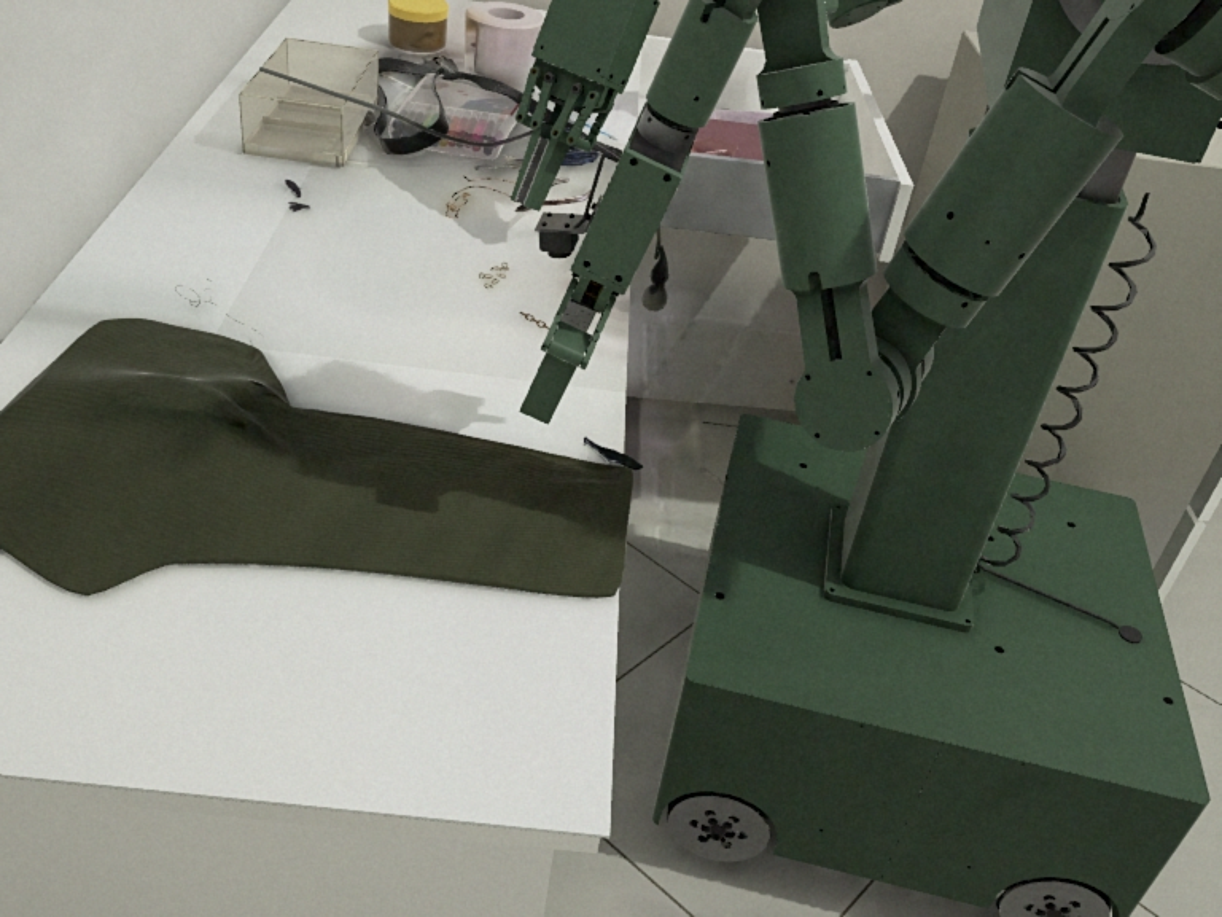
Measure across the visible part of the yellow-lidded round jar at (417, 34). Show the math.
True size: about 7.9 cm
Edge pixels: (388, 31), (446, 38)
Size in pixels = sqrt((446 - 388)^2 + (38 - 31)^2) = 58 px
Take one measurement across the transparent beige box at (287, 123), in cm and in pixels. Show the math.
True size: about 12.9 cm
Edge pixels: (240, 108), (353, 146)
Size in pixels = sqrt((353 - 240)^2 + (146 - 108)^2) = 119 px
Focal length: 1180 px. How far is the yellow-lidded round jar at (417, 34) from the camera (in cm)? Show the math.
Depth = focal length * true size / size in pixels = 1180 * 7.9 / 58 = 160.7 cm
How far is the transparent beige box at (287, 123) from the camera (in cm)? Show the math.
Depth = focal length * true size / size in pixels = 1180 * 12.9 / 119 = 127.9 cm
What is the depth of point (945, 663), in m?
1.365
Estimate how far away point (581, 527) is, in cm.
86.2
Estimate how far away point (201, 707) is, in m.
0.705
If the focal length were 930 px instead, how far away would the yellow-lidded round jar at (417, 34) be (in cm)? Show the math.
Depth = focal length * true size / size in pixels = 930 * 7.9 / 58 = 126.7 cm
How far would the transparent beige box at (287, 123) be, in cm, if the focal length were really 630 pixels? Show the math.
Depth = focal length * true size / size in pixels = 630 * 12.9 / 119 = 68.3 cm
